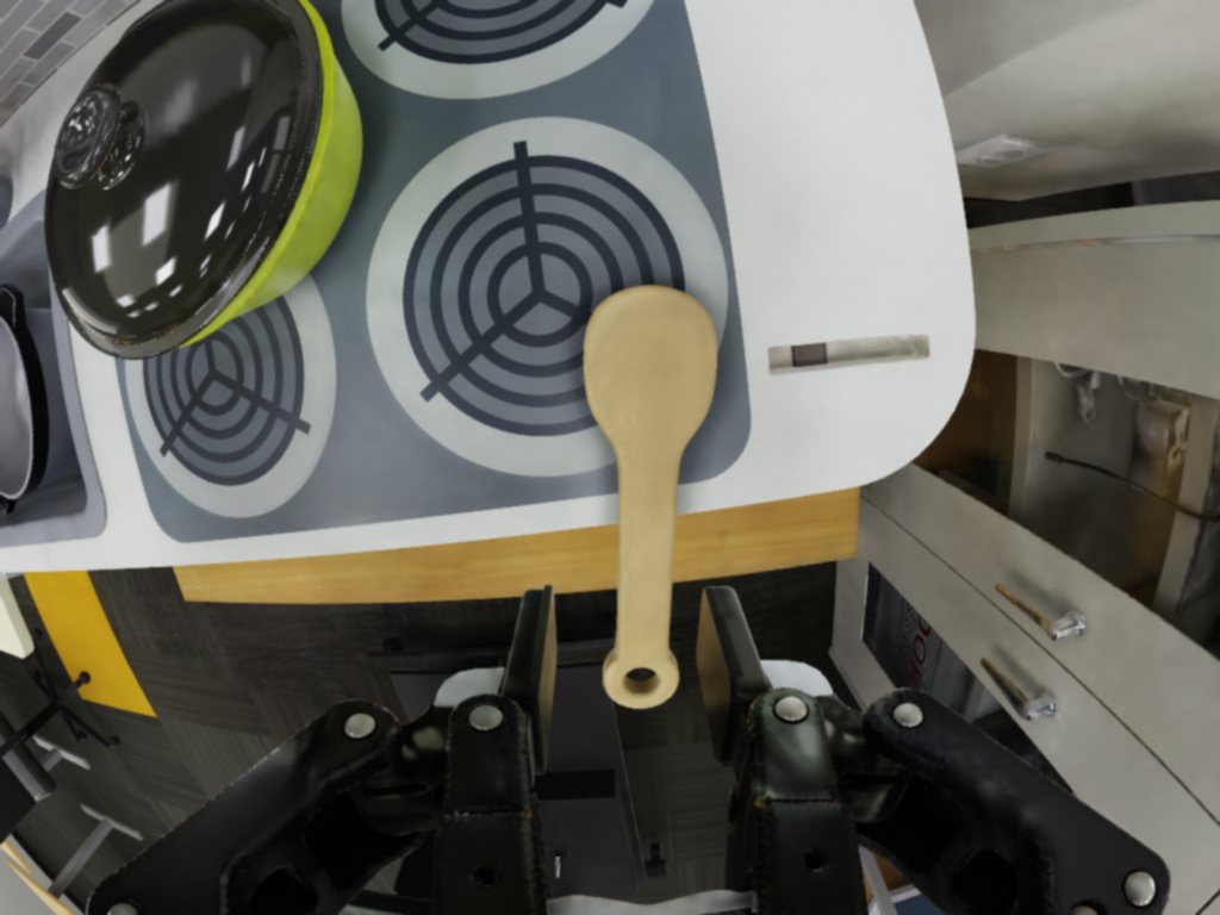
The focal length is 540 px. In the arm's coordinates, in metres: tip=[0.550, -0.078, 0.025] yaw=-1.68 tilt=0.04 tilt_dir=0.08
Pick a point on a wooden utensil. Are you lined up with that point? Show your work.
Wooden utensil: at (666, 392)
Going straight down, the gripper lands at: (624, 537)
Error right in the image ≈ 0.012 m
Error up in the image ≈ 0.046 m
Image right, in the arm's axes = (cos(yaw), sin(yaw)) = (cos(-1.68), sin(-1.68)) = (-0.109, -0.994)
Image up, in the arm's axes = (-sin(yaw), cos(yaw)) = (0.994, -0.109)
Move = error right × image right + error up × image up = 0.012 × (-0.109, -0.994) + 0.046 × (0.994, -0.109) = (0.044, -0.017) m
Goal = tip + move = (0.550, -0.078) + (0.044, -0.017) = (0.594, -0.095) m
Length of the move = √(0.044² + (-0.017)²) = 0.047 m
Lined up (within 0.02 m)? 0.047 ≥ 0.02, so no
